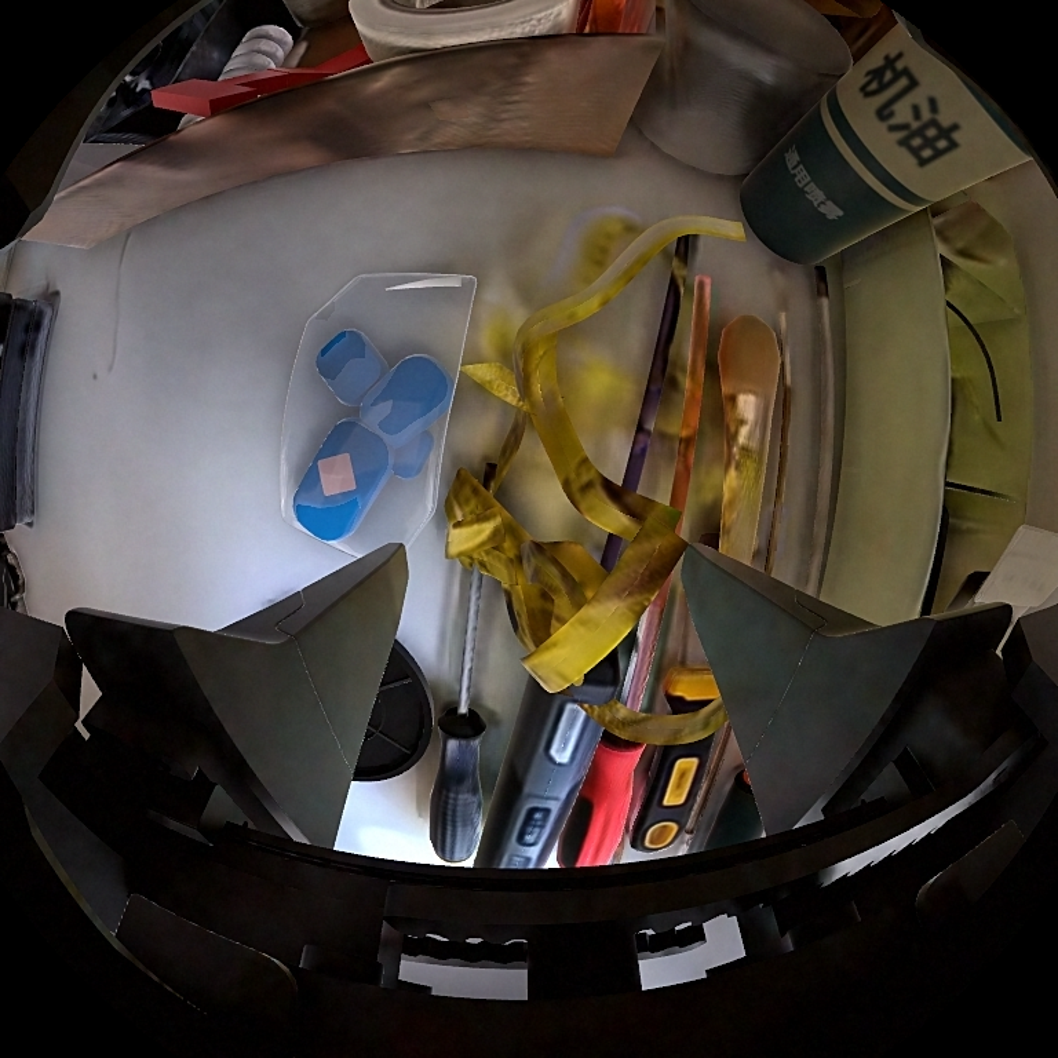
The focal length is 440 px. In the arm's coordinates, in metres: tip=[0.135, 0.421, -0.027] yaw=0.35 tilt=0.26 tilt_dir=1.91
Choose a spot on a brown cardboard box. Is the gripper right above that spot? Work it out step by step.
Brown cardboard box: at (543, 109)
Spot straight below the gripper: (546, 559)
Offset right in the picture ≈ -0.001 m
Offset up in the picture ≈ 0.148 m
Picture right, in the arm's axes = (cos(yaw), sin(yaw)) = (cos(0.35), sin(0.35)) = (0.939, 0.343)
Picture up, in the arm's axes = (-sin(yaw), cos(yaw)) = (-0.343, 0.939)
Move = offset right × picture right + offset up × picture up = -0.001 × (0.939, 0.343) + 0.148 × (-0.343, 0.939) = (-0.052, 0.139) m
Goal = tip + move = (0.135, 0.421) + (-0.052, 0.139) = (0.083, 0.560) m
Distance to move = √((-0.052)² + 0.139²) = 0.148 m
Lined up (within 0.02 m)? 0.148 ≥ 0.02, so no
